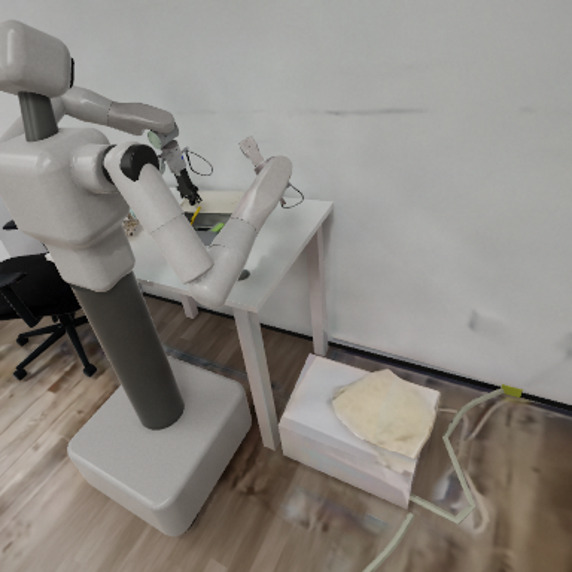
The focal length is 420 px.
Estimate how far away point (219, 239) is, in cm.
90.3
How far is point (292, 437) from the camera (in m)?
1.448
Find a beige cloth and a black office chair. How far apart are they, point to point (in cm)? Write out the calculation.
Beige cloth: at (379, 395), depth ≈ 142.2 cm
Black office chair: at (23, 297), depth ≈ 195.1 cm
Offset across the image ≈ 150.4 cm
Depth offset = 195.1 - 142.2 = 52.9 cm
Straight-line distance = √(offset across the image² + depth offset²) = √(150.4² + 52.9²) = 159.4 cm
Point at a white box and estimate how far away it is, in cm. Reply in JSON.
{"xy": [385, 475], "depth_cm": 129.2}
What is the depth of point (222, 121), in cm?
152.5
